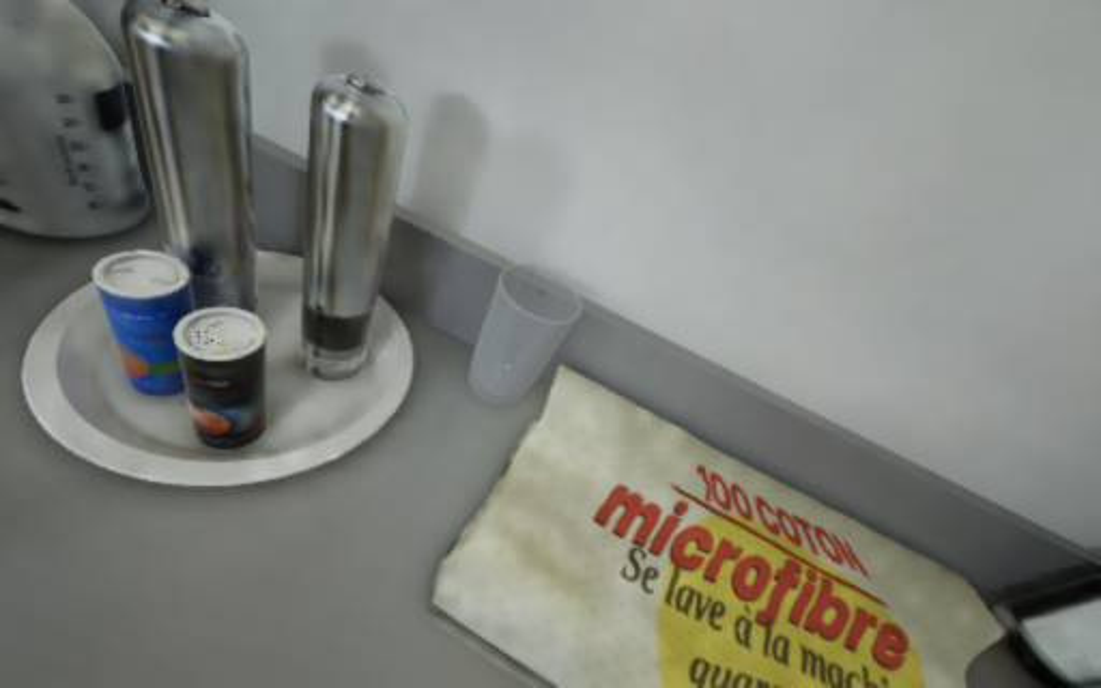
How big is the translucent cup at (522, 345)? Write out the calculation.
True size ~ 13.0 cm
Opposite edges: (501, 406), (548, 271)
Size in the image = sqrt((548 - 501)**2 + (406 - 271)**2) = 143 px
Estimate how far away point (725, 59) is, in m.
0.277
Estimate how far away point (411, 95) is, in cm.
33.1
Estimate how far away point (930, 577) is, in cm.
45.4
